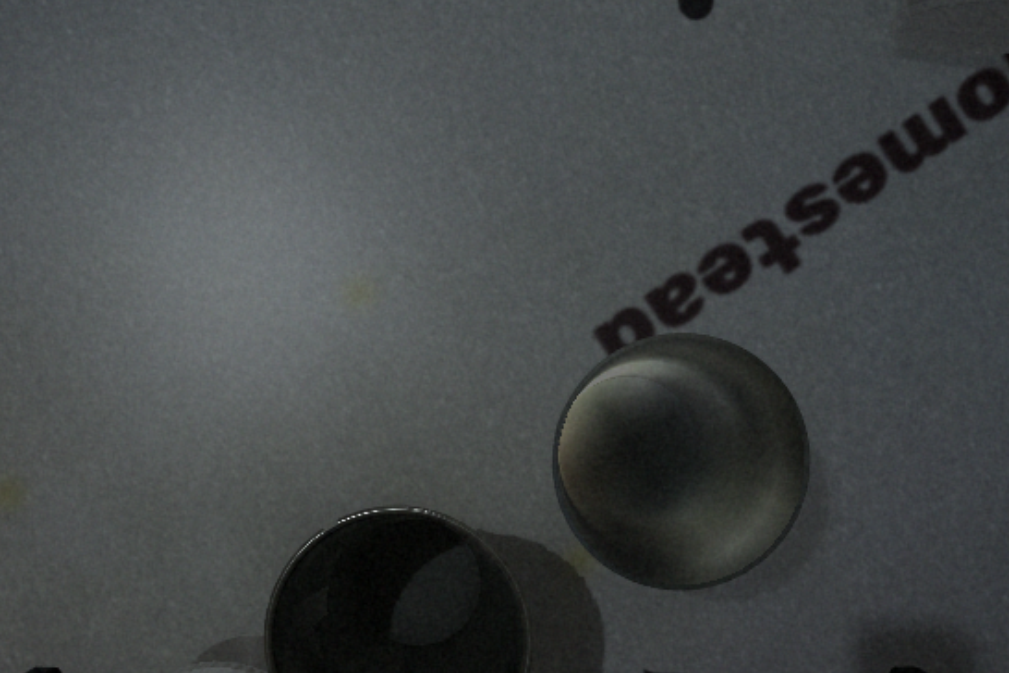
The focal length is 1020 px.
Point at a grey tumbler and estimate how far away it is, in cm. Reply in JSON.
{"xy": [649, 459], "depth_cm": 40.0}
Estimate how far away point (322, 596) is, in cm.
35.5
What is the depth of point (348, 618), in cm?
38.3
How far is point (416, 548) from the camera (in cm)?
40.0
